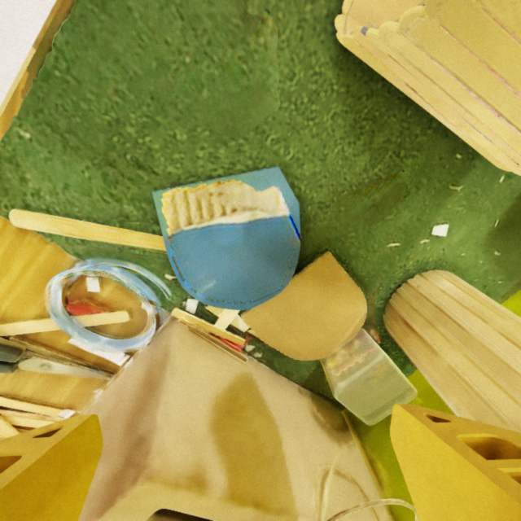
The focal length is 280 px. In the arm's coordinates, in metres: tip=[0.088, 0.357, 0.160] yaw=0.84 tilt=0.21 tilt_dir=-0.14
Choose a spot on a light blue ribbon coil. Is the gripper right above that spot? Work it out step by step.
Light blue ribbon coil: pixel (50, 290)
Going straight down, the gripper lands at: (232, 279)
Offset right in the image ≈ -0.101 m
Offset up in the image ≈ 0.000 m
Image right, in the arm's axes = (cos(yaw), sin(yaw)) = (cos(0.84), sin(0.84)) = (0.667, 0.745)
Image up, in the arm's axes = (-sin(yaw), cos(yaw)) = (-0.745, 0.667)
Move = offset right × image right + offset up × image up = -0.101 × (0.667, 0.745) + 0.000 × (-0.745, 0.667) = (-0.067, -0.075) m
New position = tip + move = (0.088, 0.357) + (-0.067, -0.075) = (0.021, 0.282) m
Distance to move = √((-0.067)² + (-0.075)²) = 0.101 m
Lined up (within 0.02 m)? 0.101 ≥ 0.02, so no
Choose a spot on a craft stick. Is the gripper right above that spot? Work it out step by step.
Craft stick: pixel (107, 235)
Going straight down, the gripper lands at: (232, 279)
Offset right in the image ≈ -0.064 m
Offset up in the image ≈ 0.030 m
Image right, in the arm's axes = (cos(yaw), sin(yaw)) = (cos(0.84), sin(0.84)) = (0.667, 0.745)
Image up, in the arm's axes = (-sin(yaw), cos(yaw)) = (-0.745, 0.667)
Move = offset right × image right + offset up × image up = -0.064 × (0.667, 0.745) + 0.030 × (-0.745, 0.667) = (-0.065, -0.028) m
New position = tip + move = (0.088, 0.357) + (-0.065, -0.028) = (0.023, 0.329) m
Distance to move = √((-0.065)² + (-0.028)²) = 0.071 m
Lined up (within 0.02 m)? 0.071 ≥ 0.02, so no
